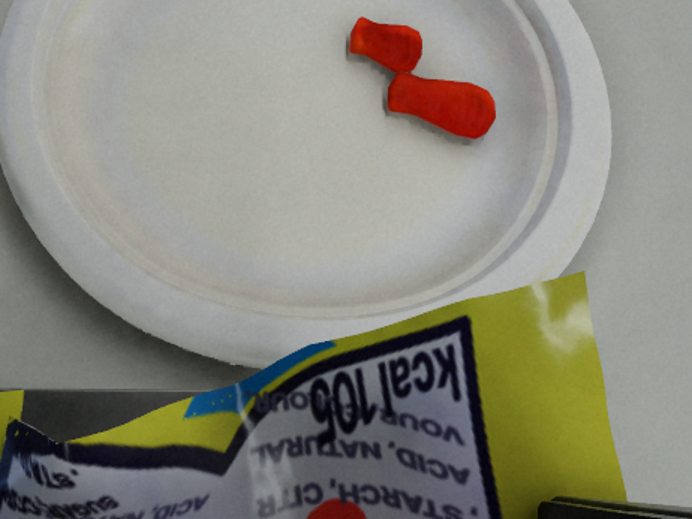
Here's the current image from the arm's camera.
Between the jelly sweet at column 442, row 106 and the surface at column 217, row 84, how far is it? Answer in a sentence.
Answer:
I'd say 5.8 cm.
The surface at column 283, row 501 and the surface at column 635, row 362: distance? Tell me briefly.
Answer:
approx 12.9 cm
If I'm looking through this camera, how far away is the jelly sweet at column 442, row 106? Tell me briefly.
Answer:
Close to 20.9 cm.
What is the depth value of the surface at column 575, row 80? Tell me briefly.
Answer:
About 21.0 cm from the camera.
